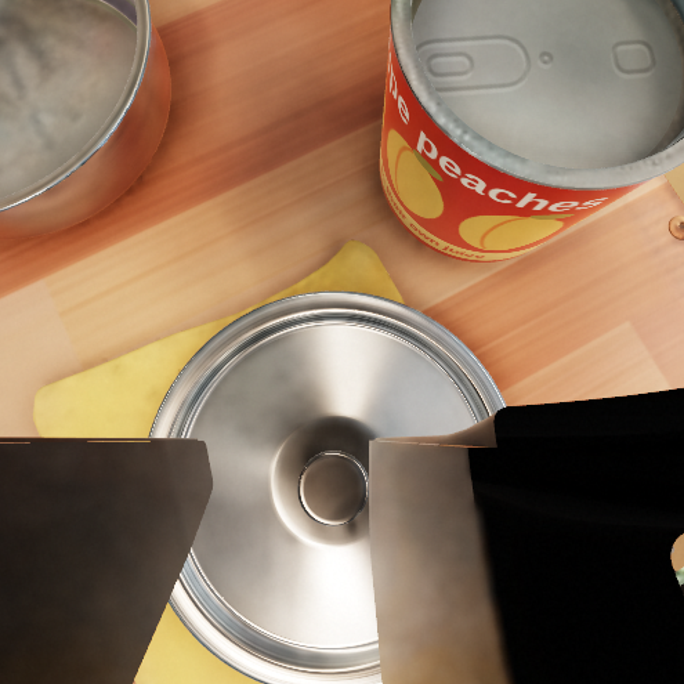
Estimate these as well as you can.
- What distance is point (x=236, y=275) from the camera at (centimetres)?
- About 12.9 centimetres.
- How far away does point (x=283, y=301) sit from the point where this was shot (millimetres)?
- About 120 millimetres.
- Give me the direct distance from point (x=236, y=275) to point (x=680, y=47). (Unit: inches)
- About 4.6 inches.
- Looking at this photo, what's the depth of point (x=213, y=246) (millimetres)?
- About 130 millimetres.
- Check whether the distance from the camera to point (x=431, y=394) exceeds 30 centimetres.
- No.
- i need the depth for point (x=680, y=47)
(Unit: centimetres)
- About 8.4 centimetres.
